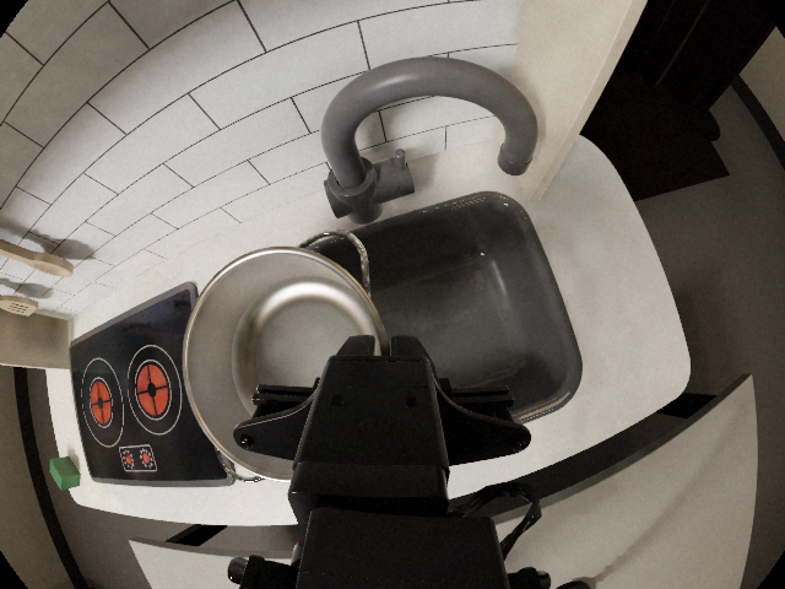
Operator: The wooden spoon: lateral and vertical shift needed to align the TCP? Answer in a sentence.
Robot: Jog 28 cm to the left and 4 cm up.
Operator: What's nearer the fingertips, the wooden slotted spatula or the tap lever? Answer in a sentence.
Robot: Pretty sure it's the tap lever.
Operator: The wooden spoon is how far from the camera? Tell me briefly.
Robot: About 17 cm.
